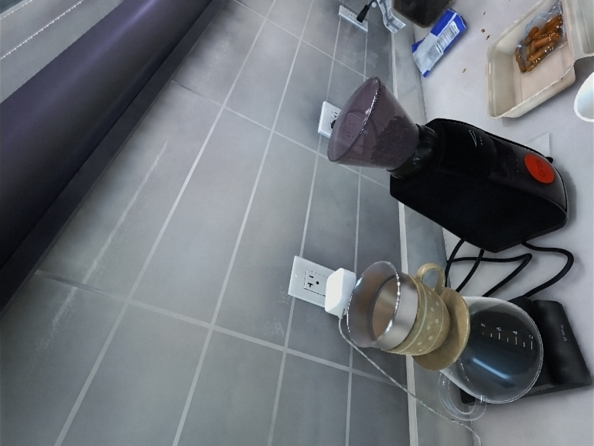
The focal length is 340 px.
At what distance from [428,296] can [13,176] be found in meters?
0.444

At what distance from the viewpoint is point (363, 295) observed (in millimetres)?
483

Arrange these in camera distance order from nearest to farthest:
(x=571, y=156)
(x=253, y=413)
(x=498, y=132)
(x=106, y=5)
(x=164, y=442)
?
1. (x=106, y=5)
2. (x=164, y=442)
3. (x=253, y=413)
4. (x=571, y=156)
5. (x=498, y=132)

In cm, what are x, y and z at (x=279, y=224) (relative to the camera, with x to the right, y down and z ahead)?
(-2.9, 0.2, 56.9)

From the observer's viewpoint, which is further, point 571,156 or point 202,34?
point 202,34

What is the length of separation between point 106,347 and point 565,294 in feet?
1.893

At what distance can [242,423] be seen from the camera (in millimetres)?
394

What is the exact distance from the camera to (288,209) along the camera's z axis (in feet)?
1.950

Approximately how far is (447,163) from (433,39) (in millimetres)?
777

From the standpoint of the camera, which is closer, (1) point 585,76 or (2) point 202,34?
(1) point 585,76

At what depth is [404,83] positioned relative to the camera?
3.449ft

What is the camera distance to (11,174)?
307 millimetres

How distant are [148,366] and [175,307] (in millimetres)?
72

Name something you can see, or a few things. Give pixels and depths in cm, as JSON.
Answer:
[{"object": "metal filter", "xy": [391, 312], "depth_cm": 47.3}, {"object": "coffee dripper", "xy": [428, 348], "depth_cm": 41.1}, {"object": "plastic bag", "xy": [539, 48], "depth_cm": 64.9}, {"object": "black coffee grinder", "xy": [467, 200], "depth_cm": 49.9}, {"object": "glass coffee carafe", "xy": [489, 361], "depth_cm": 41.7}]

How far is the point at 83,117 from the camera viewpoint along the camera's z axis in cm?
40.1

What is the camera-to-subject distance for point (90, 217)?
0.438 metres

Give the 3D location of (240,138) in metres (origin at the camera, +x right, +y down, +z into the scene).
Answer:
(-0.103, -0.154, 0.632)

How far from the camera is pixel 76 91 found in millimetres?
358
